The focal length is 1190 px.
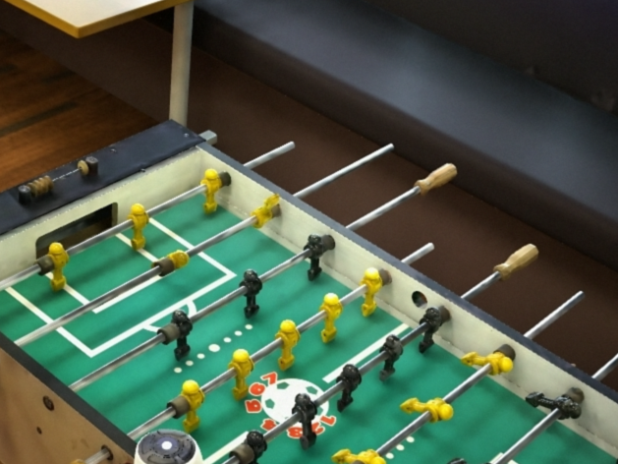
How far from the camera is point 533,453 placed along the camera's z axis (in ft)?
6.923

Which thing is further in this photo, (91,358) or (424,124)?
(424,124)

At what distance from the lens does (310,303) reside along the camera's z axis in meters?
2.385

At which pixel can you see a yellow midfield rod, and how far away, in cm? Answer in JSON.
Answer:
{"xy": [240, 373], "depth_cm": 207.9}

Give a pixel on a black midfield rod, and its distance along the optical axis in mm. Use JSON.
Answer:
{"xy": [309, 410], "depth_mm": 2010}

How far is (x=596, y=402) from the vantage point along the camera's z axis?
210.9cm

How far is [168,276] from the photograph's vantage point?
7.891ft

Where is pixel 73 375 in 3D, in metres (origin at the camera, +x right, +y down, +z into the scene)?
(-0.425, 0.257, 2.147)

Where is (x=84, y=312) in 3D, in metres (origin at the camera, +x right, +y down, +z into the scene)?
(-0.410, 0.146, 2.171)

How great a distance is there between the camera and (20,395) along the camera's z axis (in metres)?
2.043

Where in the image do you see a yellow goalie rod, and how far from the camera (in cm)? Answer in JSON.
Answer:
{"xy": [53, 263], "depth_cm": 226.7}

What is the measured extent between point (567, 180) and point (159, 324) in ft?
4.528

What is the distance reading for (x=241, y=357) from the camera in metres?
2.073

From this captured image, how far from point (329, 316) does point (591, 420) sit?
511 mm

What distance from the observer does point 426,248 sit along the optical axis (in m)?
2.438

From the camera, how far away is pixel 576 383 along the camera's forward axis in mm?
2125

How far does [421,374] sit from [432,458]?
216 millimetres

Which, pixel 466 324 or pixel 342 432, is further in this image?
pixel 466 324

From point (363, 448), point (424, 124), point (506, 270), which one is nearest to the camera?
point (363, 448)

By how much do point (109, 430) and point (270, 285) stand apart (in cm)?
60.8

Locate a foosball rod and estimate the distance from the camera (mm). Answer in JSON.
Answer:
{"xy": [434, 412], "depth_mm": 2041}
